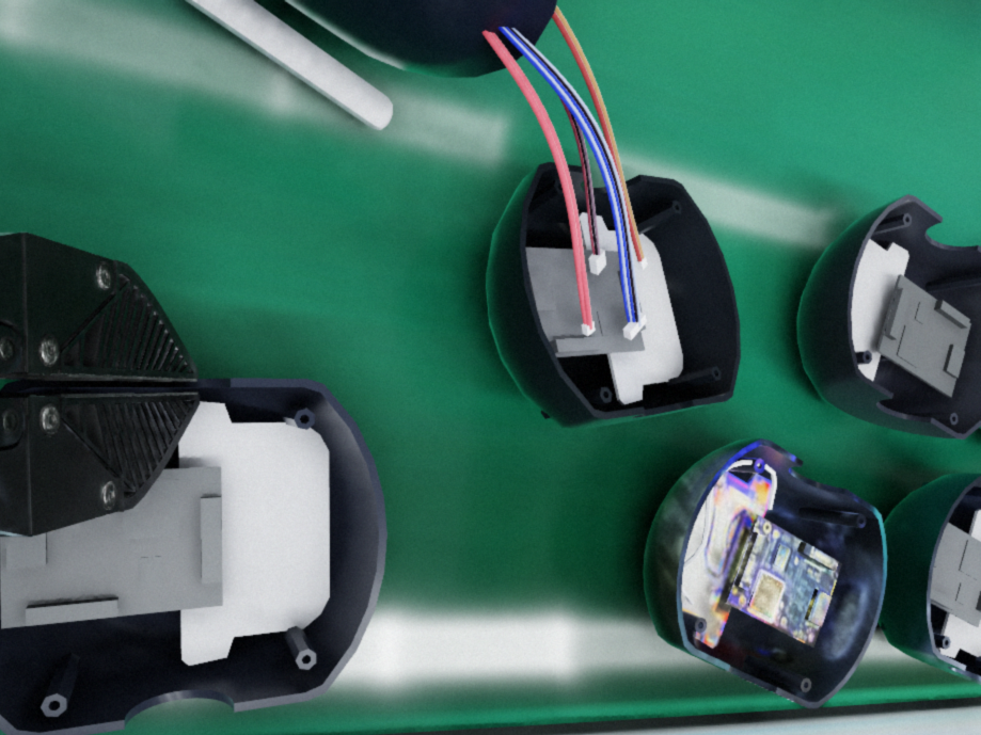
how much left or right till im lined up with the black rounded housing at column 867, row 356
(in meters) Looks like 0.254 m to the right.
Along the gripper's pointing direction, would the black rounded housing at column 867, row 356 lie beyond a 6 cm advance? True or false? true
